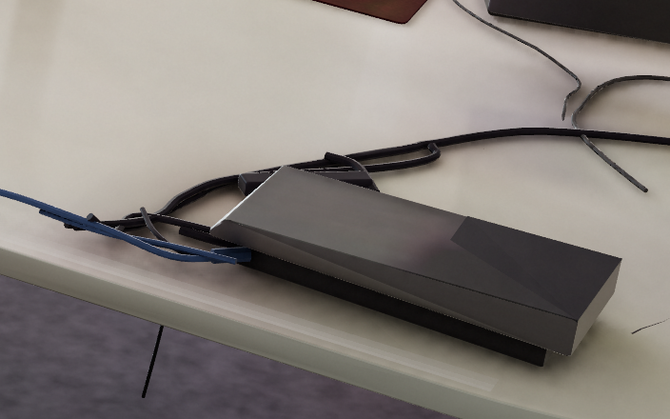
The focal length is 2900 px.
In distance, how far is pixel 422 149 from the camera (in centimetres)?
225.8

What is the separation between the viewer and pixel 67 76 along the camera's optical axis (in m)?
2.286

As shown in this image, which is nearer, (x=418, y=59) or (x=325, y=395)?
(x=418, y=59)

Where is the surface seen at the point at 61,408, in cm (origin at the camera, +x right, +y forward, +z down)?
(-30.9, 327.6, 22.4)

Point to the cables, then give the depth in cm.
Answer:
[109, 229], 201.5 cm

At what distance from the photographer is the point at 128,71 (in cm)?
231.1

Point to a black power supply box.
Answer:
(541, 278)

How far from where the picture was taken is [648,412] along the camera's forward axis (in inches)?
76.23

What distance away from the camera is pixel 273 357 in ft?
6.464

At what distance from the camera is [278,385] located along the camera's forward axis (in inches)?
133.53

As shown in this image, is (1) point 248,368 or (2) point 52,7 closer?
(2) point 52,7

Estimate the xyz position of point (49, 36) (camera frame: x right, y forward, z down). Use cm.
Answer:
(-23.2, 235.1, -14.0)

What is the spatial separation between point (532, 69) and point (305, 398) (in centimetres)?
101.8

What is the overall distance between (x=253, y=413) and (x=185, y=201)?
1.242 m

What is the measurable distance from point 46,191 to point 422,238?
287 millimetres

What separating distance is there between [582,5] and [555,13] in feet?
0.082

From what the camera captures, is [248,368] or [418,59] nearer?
[418,59]

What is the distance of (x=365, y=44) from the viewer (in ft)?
7.973

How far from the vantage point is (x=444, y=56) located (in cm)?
243.0
